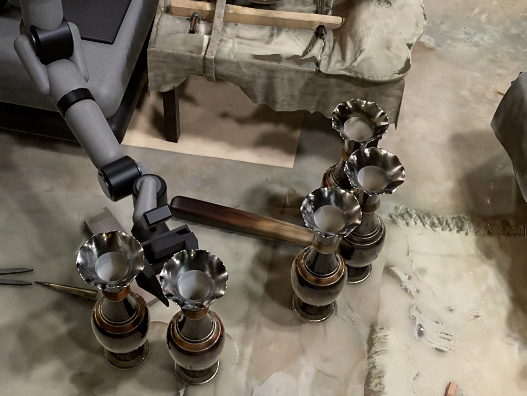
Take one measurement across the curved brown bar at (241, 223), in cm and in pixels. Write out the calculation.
Physical span ~ 4.3 cm
Edges: (239, 232), (244, 211)
Span in pixels = sqrt((244 - 239)**2 + (232 - 211)**2) = 22 px
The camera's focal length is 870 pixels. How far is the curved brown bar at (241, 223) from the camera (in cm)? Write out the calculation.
Depth = focal length * physical span / span in pixels = 870 * 4.3 / 22 = 170.0 cm
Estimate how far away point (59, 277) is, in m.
1.61
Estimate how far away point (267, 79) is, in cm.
160.4
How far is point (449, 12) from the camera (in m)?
2.08
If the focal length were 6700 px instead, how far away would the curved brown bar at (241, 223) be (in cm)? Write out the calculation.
Depth = focal length * physical span / span in pixels = 6700 * 4.3 / 22 = 1309.5 cm
